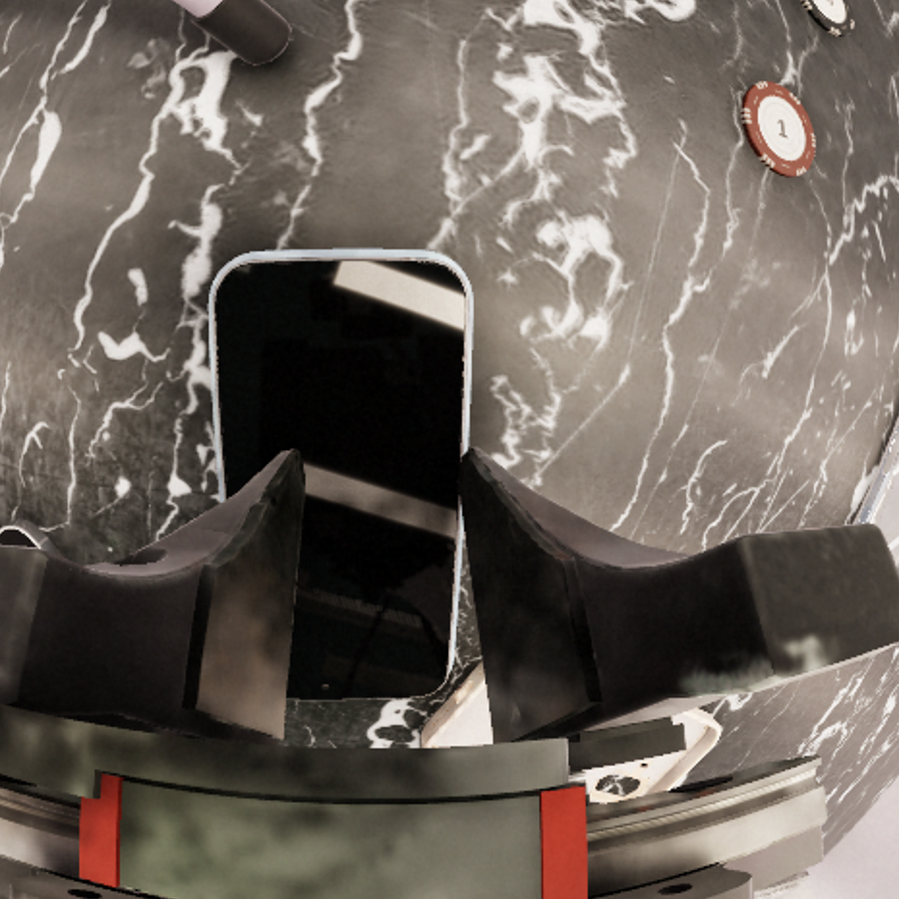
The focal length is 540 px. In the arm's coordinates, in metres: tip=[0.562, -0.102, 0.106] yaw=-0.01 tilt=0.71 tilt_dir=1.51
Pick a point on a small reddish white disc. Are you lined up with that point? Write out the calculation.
Small reddish white disc: at (787, 147)
Spot straight below the gripper: (379, 428)
Gap right in the picture ≈ 0.155 m
Gap up in the picture ≈ 0.108 m
Picture right, in the arm's axes = (cos(yaw), sin(yaw)) = (cos(-0.01), sin(-0.01)) = (1.000, -0.010)
Picture up, in the arm's axes = (-sin(yaw), cos(yaw)) = (0.010, 1.000)
Move = gap right · picture right + gap up · picture up = 0.155 · (1.000, -0.010) + 0.108 · (0.010, 1.000) = (0.156, 0.106) m
Goal = tip + move = (0.562, -0.102) + (0.156, 0.106) = (0.718, 0.004) m
Distance to move = √(0.156² + 0.106²) = 0.189 m
Lined up (within 0.02 m)? 0.189 ≥ 0.02, so no
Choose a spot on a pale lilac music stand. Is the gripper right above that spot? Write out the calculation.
Pale lilac music stand: at (227, 22)
Spot straight below the gripper: (379, 428)
Gap right in the picture ≈ -0.041 m
Gap up in the picture ≈ 0.118 m
Picture right, in the arm's axes = (cos(yaw), sin(yaw)) = (cos(-0.01), sin(-0.01)) = (1.000, -0.010)
Picture up, in the arm's axes = (-sin(yaw), cos(yaw)) = (0.010, 1.000)
Move = gap right · picture right + gap up · picture up = -0.041 · (1.000, -0.010) + 0.118 · (0.010, 1.000) = (-0.040, 0.118) m
Goal = tip + move = (0.562, -0.102) + (-0.040, 0.118) = (0.522, 0.016) m
Distance to move = √((-0.040)² + 0.118²) = 0.125 m
Lined up (within 0.02 m)? 0.125 ≥ 0.02, so no
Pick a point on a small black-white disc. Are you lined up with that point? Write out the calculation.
Small black-white disc: at (818, 20)
Spot straight below the gripper: (379, 428)
Gap right in the picture ≈ 0.187 m
Gap up in the picture ≈ 0.181 m
Picture right, in the arm's axes = (cos(yaw), sin(yaw)) = (cos(-0.01), sin(-0.01)) = (1.000, -0.010)
Picture up, in the arm's axes = (-sin(yaw), cos(yaw)) = (0.010, 1.000)
Move = gap right · picture right + gap up · picture up = 0.187 · (1.000, -0.010) + 0.181 · (0.010, 1.000) = (0.189, 0.179) m
Goal = tip + move = (0.562, -0.102) + (0.189, 0.179) = (0.751, 0.077) m
Distance to move = √(0.189² + 0.179²) = 0.260 m
Lined up (within 0.02 m)? 0.260 ≥ 0.02, so no
